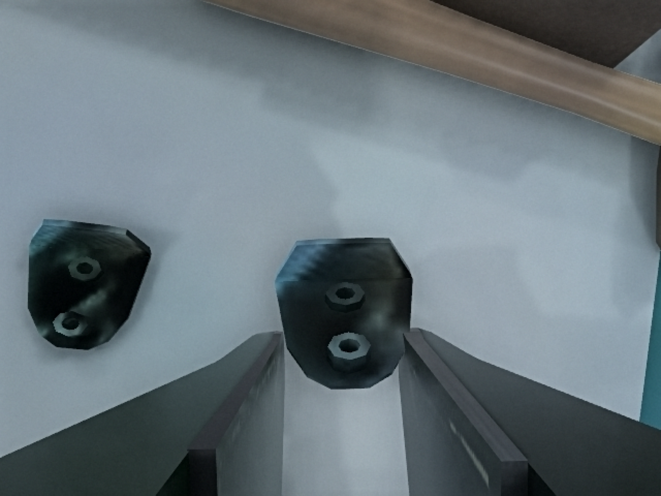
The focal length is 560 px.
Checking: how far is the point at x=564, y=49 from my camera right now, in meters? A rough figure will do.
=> 0.17m
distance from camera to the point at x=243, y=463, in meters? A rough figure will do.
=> 0.07m
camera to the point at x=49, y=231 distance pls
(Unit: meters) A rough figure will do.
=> 0.14m
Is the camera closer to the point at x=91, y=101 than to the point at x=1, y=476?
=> nope
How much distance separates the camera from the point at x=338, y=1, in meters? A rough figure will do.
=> 0.15m
